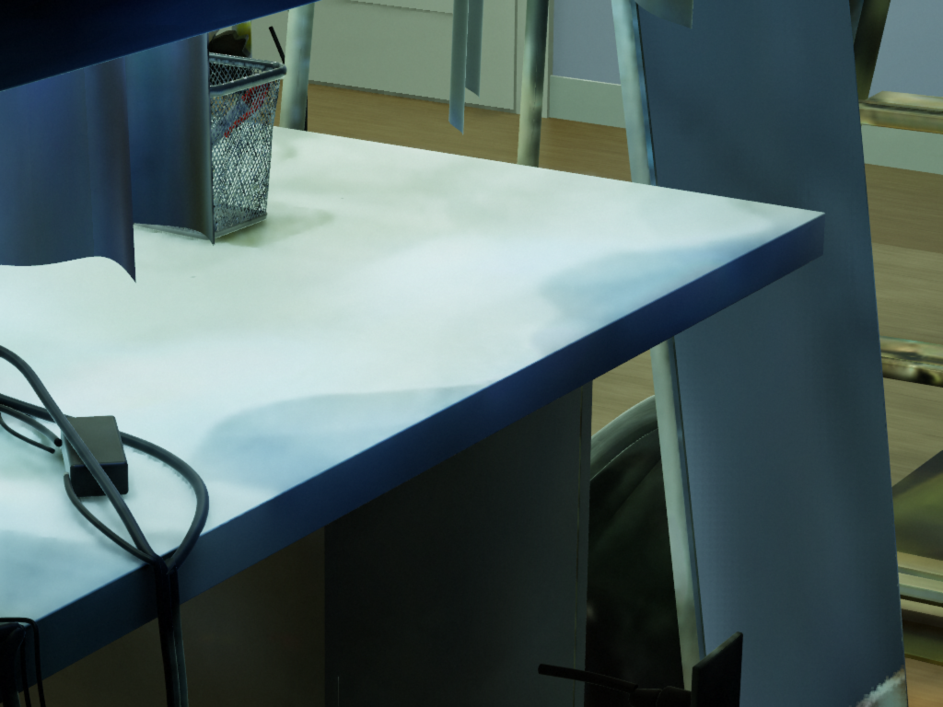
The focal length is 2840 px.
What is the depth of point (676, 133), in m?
2.280
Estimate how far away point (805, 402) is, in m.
2.480
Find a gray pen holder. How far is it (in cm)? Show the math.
Position in the image: (224, 219)
Edge pixels: (247, 58), (252, 224)
Size in pixels = sqrt((252 - 247)^2 + (224 - 58)^2) = 166 px
Actual size: about 11.6 cm
Depth = focal length * actual size / size in pixels = 2840 * 11.6 / 166 = 198.5 cm
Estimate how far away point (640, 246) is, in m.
1.930
